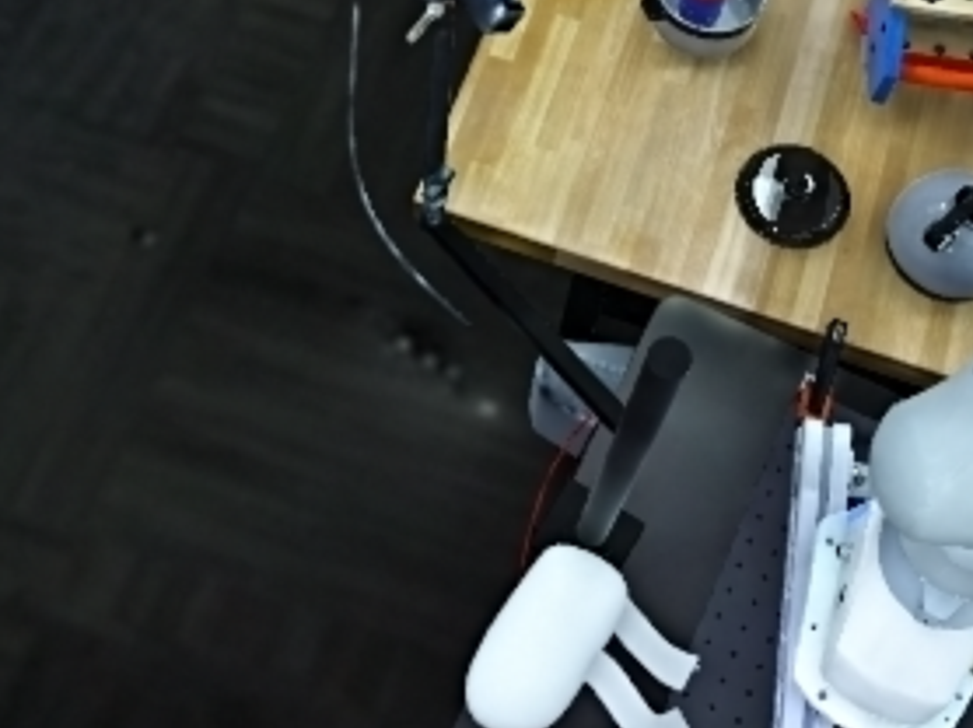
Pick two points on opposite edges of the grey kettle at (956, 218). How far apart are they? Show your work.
Actual size ~ 13.3 cm
Opposite edges: (940, 300), (966, 171)
Size in the image = sqrt((966 - 940)**2 + (300 - 171)**2) = 132 px
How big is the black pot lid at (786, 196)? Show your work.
Actual size ~ 12.1 cm
Opposite edges: (735, 196), (849, 196)
Size in the image = 849 - 735 = 114 px
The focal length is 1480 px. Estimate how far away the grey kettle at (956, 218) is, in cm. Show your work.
Depth = focal length * actual size / size in the image = 1480 * 13.3 / 132 = 149.1 cm
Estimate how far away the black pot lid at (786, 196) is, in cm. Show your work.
Depth = focal length * actual size / size in the image = 1480 * 12.1 / 114 = 157.1 cm
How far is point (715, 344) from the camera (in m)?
1.481
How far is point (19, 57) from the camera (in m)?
2.401
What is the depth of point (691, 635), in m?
1.346
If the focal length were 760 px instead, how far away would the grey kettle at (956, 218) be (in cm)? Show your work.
Depth = focal length * actual size / size in the image = 760 * 13.3 / 132 = 76.6 cm
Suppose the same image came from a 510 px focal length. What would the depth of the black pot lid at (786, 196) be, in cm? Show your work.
Depth = focal length * actual size / size in the image = 510 * 12.1 / 114 = 54.1 cm
